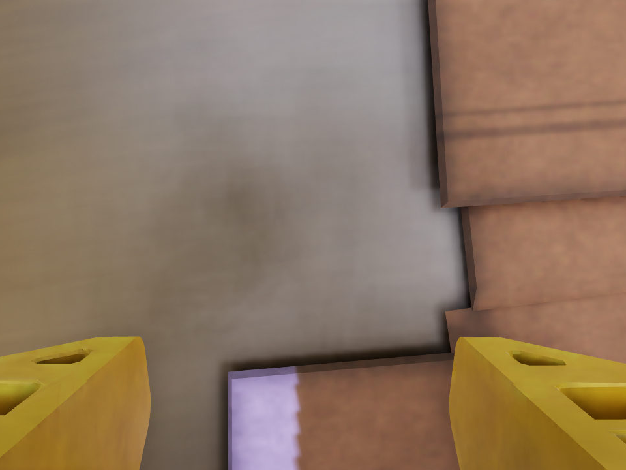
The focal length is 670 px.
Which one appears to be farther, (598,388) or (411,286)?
(411,286)

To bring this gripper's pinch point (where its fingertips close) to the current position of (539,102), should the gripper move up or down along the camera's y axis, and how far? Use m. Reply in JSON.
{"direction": "up", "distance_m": 0.046}

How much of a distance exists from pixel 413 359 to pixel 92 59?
0.319 ft

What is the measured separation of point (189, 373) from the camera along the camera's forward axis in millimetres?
150

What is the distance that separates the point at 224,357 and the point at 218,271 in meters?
0.02

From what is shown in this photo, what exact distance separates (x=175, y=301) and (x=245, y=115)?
44mm

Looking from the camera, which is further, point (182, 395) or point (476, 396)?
point (182, 395)

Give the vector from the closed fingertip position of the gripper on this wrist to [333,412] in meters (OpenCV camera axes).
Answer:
(0.007, 0.019, 0.051)

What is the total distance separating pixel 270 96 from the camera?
5.85 inches

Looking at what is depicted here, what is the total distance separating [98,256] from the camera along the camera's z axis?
0.491 feet

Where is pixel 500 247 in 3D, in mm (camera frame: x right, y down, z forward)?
(40, 3, 144)

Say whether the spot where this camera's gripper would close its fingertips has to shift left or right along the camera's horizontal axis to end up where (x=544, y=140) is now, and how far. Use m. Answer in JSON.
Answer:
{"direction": "right", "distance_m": 0.050}

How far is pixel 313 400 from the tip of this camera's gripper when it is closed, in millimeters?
54

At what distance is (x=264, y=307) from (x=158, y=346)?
0.03 metres

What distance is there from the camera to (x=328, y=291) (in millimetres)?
149

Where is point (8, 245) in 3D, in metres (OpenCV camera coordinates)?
(-0.069, 0.002, 0.150)

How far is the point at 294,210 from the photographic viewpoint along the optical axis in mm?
149

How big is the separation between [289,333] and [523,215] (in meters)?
0.06

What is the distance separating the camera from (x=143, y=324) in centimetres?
15.0

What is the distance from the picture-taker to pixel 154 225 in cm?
14.9

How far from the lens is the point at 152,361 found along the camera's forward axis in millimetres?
150

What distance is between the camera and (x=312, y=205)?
149mm

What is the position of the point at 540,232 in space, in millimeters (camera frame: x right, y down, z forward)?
(48, -1, 143)

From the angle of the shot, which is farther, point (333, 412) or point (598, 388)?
point (333, 412)
